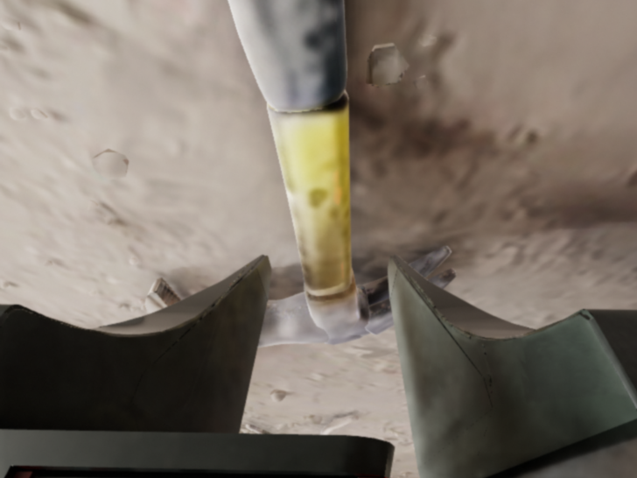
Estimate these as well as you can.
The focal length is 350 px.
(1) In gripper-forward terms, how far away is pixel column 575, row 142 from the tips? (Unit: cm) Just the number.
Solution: 1.0
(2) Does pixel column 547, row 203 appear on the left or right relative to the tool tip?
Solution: right
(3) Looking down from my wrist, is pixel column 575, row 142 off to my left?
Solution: No
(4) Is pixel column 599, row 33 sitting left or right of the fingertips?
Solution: right
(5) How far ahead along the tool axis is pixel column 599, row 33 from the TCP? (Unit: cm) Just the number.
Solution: 1.0
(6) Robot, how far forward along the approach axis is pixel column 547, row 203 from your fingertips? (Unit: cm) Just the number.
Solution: 1.0
